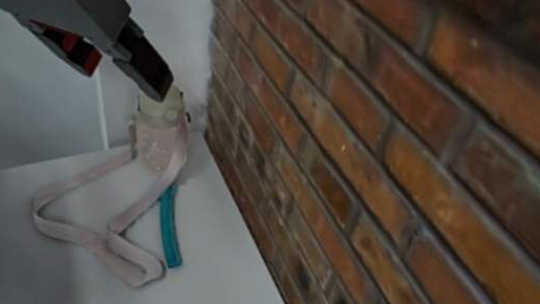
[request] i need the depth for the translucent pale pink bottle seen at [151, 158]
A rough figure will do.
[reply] ~88 centimetres
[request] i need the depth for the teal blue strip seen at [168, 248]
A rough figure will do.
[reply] ~79 centimetres
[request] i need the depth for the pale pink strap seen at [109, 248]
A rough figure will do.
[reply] ~78 centimetres
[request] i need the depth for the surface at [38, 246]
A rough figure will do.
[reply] ~77 centimetres
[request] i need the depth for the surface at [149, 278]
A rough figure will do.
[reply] ~75 centimetres
